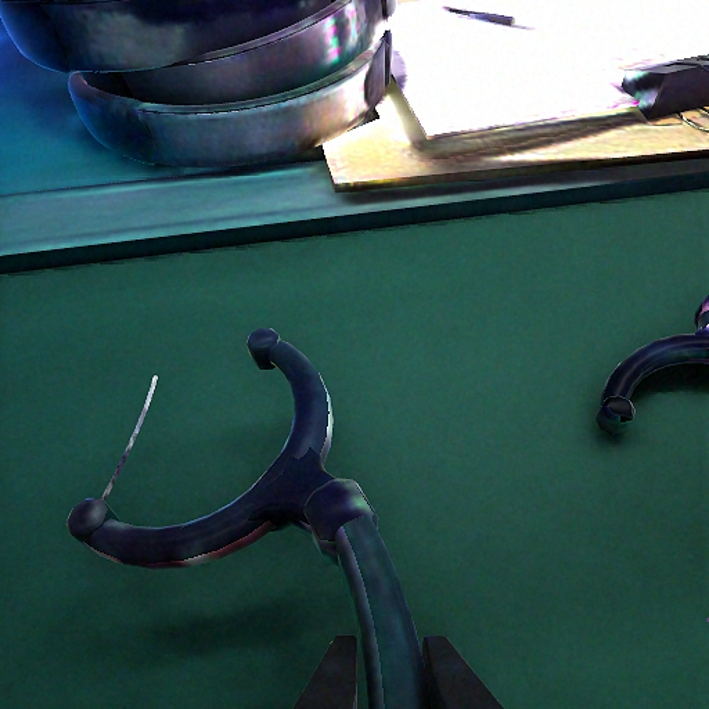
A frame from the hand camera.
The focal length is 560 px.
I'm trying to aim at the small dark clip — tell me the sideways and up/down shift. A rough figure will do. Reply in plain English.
To line the gripper up with the small dark clip, it should move 0.14m right and 0.15m up.
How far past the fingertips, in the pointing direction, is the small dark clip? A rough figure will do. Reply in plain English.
Looking down the gripper's axis, the fingertips are behind the small dark clip by 0.21m.
